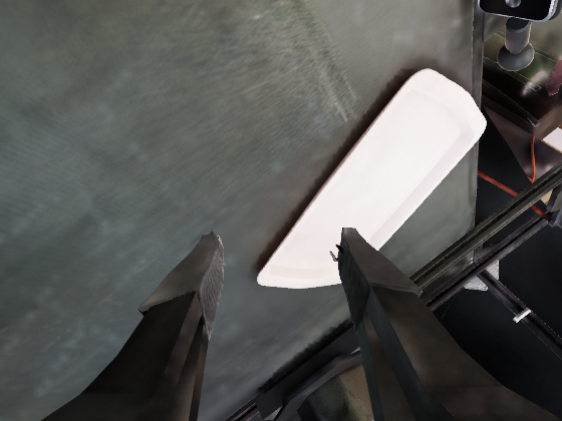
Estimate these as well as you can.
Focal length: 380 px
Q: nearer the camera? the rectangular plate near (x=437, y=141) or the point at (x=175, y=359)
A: point at (x=175, y=359)
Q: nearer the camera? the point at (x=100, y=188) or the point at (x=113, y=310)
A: point at (x=100, y=188)
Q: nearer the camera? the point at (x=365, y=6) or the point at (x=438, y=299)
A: point at (x=365, y=6)
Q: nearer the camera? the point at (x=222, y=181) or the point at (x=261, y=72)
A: point at (x=261, y=72)
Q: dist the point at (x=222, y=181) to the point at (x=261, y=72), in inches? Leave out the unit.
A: 2.9
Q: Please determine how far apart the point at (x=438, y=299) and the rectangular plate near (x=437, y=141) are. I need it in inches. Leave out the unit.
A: 17.9
